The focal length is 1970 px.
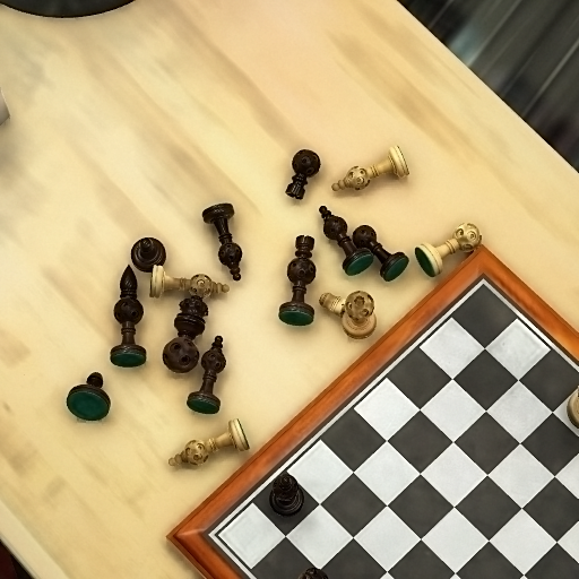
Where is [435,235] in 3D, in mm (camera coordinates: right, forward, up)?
(130, 1756, 48)

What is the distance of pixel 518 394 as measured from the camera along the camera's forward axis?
1.681 metres

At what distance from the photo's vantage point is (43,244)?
176.2cm

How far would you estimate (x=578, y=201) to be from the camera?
176.5 cm

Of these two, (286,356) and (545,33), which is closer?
(286,356)

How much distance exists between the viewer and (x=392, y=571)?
162.9 centimetres

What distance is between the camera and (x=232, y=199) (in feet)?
5.818

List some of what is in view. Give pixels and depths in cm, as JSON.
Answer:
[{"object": "light pawn", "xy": [233, 433], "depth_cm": 166.6}, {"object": "dark pawn", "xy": [228, 248], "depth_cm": 173.3}, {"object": "dark bishop", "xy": [127, 352], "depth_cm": 169.0}, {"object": "dark rook", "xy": [292, 310], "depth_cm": 170.1}]

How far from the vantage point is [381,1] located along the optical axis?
1.841 metres

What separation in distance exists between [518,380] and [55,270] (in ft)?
1.377

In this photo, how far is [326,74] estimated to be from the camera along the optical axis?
1816mm

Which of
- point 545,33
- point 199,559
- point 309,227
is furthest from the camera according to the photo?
point 545,33

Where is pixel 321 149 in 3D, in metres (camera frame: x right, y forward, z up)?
(0.029, 1.789, 0.127)

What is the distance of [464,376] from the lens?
1.688 meters

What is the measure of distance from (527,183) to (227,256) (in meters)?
0.279

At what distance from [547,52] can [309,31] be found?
44.21 inches

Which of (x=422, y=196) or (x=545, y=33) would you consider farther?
(x=545, y=33)

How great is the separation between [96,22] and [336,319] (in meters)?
0.371
